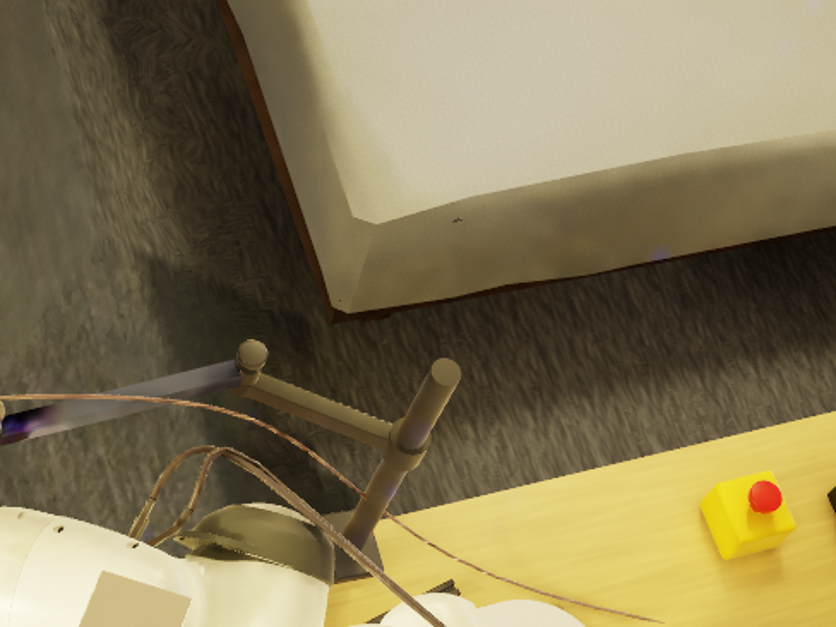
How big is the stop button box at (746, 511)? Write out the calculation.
Actual size ≈ 9.1 cm
Endpoints: (733, 479), (762, 549)
Apparent size = √((762 - 733)² + (549 - 479)²) = 76 px
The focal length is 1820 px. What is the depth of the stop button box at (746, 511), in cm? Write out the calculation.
Distance = focal length · actual size / apparent size = 1820 · 9.1 / 76 = 217.9 cm
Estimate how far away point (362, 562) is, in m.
1.305
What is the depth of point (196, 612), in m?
1.240
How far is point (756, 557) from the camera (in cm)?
217.7
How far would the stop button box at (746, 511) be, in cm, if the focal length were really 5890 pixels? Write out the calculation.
Distance = focal length · actual size / apparent size = 5890 · 9.1 / 76 = 705.2 cm
